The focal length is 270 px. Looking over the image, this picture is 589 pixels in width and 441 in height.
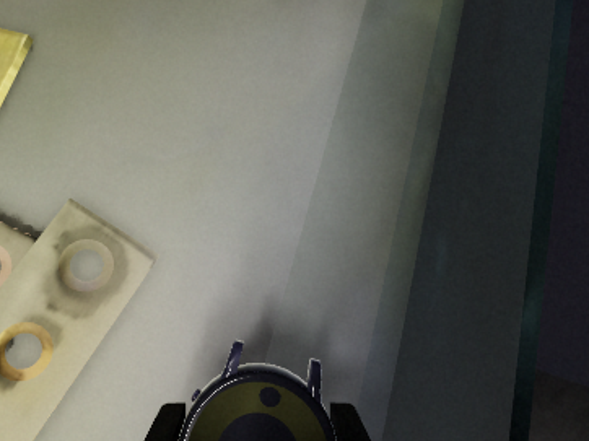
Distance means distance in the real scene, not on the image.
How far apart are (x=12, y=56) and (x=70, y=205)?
0.102 metres

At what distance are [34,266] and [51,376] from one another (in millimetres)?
50

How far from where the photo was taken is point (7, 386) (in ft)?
0.333

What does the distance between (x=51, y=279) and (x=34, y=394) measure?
49 mm

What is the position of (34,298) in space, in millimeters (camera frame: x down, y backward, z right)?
(36, -108, -123)

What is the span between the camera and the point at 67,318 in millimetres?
111

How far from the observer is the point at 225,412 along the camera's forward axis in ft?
0.264

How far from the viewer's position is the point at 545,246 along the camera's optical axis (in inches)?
6.28

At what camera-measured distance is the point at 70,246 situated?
0.379 ft

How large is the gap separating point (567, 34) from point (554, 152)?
8.0cm

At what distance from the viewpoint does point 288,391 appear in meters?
0.084

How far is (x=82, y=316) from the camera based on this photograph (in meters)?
0.113

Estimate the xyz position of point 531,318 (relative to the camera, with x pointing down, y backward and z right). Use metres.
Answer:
(0.046, -0.151, 0.109)

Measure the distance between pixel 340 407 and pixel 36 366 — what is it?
0.130 meters

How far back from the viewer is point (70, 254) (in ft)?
0.377

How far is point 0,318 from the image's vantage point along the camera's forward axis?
0.341 ft

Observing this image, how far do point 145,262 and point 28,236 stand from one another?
0.190 feet

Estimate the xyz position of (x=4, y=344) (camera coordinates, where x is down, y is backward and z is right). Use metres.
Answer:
(0.055, -0.103, -0.132)
